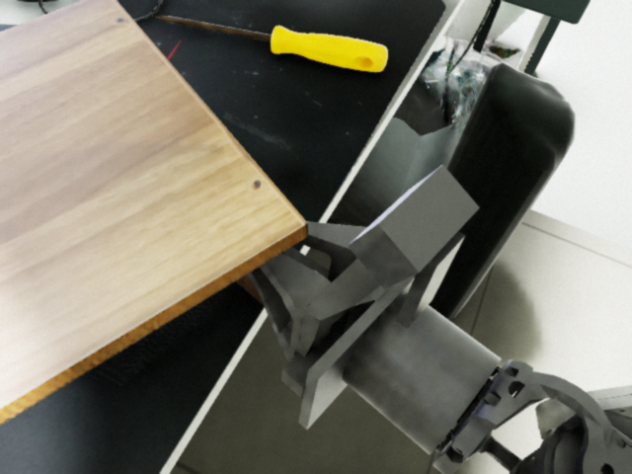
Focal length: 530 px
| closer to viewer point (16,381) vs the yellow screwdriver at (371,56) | point (16,381) |
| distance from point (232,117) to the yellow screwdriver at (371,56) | 0.138 meters |
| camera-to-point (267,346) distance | 1.119 meters |
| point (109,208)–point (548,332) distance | 1.181 meters |
